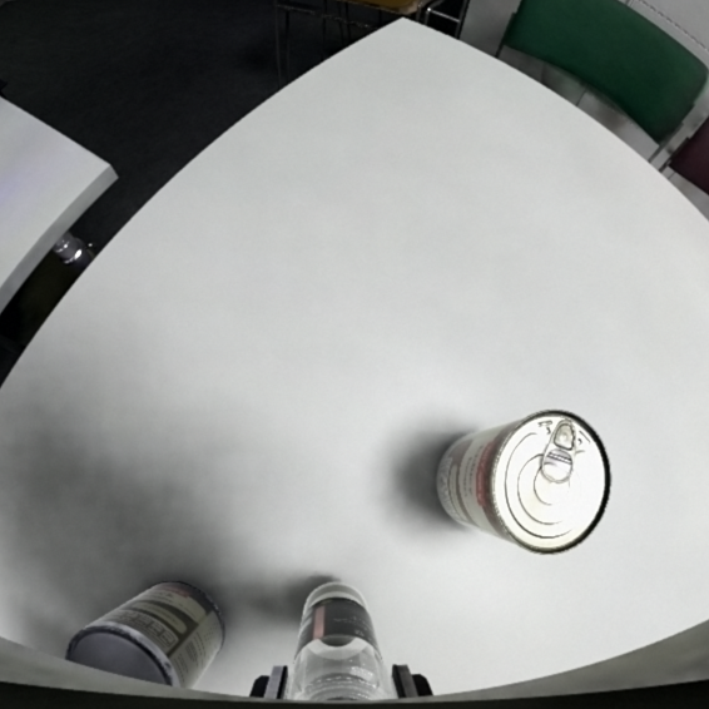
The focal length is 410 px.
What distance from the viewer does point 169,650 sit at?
0.531 ft

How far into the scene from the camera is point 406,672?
13.2cm

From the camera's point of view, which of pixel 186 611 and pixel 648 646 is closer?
pixel 648 646

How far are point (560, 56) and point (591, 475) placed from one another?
1.085 meters

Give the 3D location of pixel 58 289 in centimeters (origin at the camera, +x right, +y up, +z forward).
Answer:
(-53.9, 13.4, 60.9)

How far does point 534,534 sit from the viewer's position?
178mm

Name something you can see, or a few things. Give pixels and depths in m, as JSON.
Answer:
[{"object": "green chair", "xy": [596, 34], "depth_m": 0.646}, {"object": "can", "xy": [479, 460], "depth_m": 0.209}]

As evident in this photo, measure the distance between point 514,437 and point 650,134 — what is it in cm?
106.6

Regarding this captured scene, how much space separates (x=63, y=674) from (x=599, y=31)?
116.6 cm

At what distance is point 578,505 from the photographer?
183mm

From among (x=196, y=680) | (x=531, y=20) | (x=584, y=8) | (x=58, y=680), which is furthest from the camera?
(x=531, y=20)

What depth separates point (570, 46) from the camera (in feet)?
2.366

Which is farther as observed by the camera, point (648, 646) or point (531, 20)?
point (531, 20)

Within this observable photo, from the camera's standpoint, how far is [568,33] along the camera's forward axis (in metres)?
0.688

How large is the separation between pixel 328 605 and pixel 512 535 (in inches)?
4.16

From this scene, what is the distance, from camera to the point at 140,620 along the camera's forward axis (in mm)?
170

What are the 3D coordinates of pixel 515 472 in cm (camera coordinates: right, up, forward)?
(8.1, -5.7, 18.7)

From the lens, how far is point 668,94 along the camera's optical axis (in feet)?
2.079
